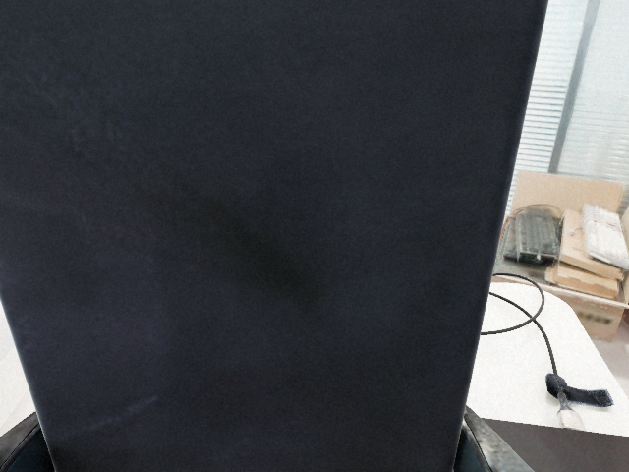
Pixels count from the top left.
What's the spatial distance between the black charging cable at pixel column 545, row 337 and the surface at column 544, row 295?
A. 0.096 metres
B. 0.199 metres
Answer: A
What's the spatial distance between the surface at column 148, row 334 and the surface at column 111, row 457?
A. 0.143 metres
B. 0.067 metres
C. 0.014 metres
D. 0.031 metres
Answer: D
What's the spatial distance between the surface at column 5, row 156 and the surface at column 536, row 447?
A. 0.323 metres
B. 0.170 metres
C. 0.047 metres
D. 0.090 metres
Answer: A
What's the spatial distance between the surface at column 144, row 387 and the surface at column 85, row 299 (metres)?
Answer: 0.020 metres.
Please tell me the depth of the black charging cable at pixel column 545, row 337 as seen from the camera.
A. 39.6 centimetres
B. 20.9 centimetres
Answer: A
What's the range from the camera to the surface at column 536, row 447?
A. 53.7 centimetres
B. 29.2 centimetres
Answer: B
